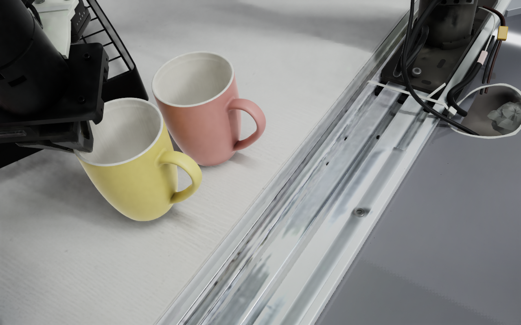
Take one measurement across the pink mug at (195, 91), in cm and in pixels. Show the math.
True size ≈ 11.6 cm
Edges: (173, 57), (235, 152)
Apparent size = √((235 − 173)² + (152 − 57)²) = 113 px
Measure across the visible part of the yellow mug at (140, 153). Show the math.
True size ≈ 7.9 cm
Edges: (95, 186), (168, 134)
Apparent size = √((168 − 95)² + (186 − 134)²) = 90 px
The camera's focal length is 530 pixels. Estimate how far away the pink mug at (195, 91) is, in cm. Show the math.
Depth = focal length × true size / apparent size = 530 × 11.6 / 113 = 54.4 cm
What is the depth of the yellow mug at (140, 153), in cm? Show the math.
Depth = focal length × true size / apparent size = 530 × 7.9 / 90 = 46.5 cm
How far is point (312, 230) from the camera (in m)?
0.506
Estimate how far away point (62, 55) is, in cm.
39.8
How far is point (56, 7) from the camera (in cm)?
42.9
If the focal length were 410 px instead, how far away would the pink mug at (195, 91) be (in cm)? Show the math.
Depth = focal length × true size / apparent size = 410 × 11.6 / 113 = 42.1 cm
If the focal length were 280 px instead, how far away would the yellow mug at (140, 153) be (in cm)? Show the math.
Depth = focal length × true size / apparent size = 280 × 7.9 / 90 = 24.6 cm
